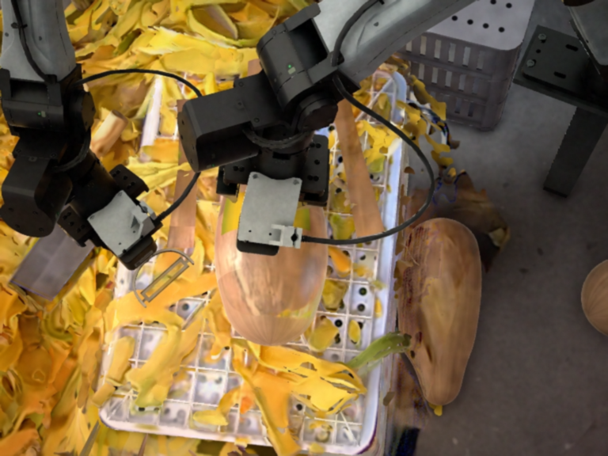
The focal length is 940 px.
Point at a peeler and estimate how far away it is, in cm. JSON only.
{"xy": [180, 252], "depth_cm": 114.9}
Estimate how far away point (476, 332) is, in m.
1.401
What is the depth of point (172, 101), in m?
1.260
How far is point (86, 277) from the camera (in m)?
1.330
